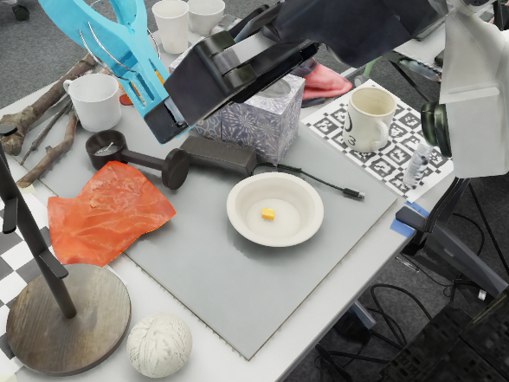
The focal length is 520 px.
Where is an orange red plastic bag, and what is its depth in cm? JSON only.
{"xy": [124, 216], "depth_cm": 82.2}
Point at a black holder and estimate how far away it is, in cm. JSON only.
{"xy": [175, 160], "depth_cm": 87.0}
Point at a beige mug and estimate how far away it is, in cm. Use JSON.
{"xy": [368, 132], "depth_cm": 95.1}
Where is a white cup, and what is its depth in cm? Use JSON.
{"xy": [172, 34], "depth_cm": 111.9}
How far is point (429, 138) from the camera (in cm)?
22.5
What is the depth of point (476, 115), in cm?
20.1
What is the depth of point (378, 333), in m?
1.53
